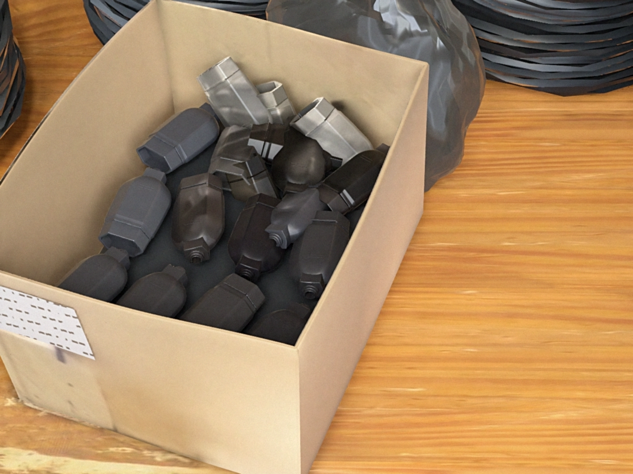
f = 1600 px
Guess how far pixel 206,158 is from the lens. Use feet.
Answer:
4.6 feet
i need the depth for pixel 54,233
Use feet.
Answer:
4.4 feet
pixel 64,450 or pixel 517,81 nearer to camera
Answer:
pixel 64,450
Report the depth value at pixel 539,284. Use feet.
Answer:
4.6 feet
For this image, is pixel 453,372 less than 3 feet away from the camera? Answer yes or no.
Answer:
no
Work out how far pixel 447,260 is from the camera's viewpoint. Use feet.
Answer:
4.7 feet
